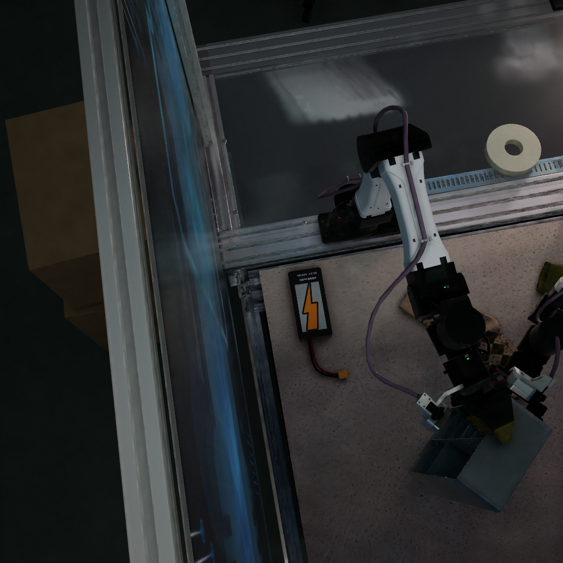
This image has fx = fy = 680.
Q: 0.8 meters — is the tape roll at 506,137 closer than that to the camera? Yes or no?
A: no
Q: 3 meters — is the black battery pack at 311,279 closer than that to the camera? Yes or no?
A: yes
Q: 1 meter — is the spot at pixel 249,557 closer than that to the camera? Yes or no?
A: yes
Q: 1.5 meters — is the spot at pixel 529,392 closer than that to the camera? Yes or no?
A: yes
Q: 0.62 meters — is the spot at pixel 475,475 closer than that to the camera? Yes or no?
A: no
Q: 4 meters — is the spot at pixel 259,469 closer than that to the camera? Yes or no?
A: yes
